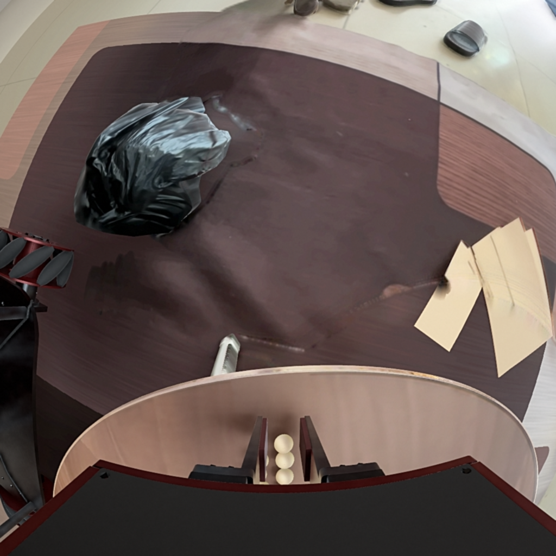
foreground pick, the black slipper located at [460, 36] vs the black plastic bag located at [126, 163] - the black plastic bag
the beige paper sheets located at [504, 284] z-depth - 48 centimetres
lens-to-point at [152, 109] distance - 39 centimetres
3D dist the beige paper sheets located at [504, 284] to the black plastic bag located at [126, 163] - 76 centimetres
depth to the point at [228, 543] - 5 centimetres
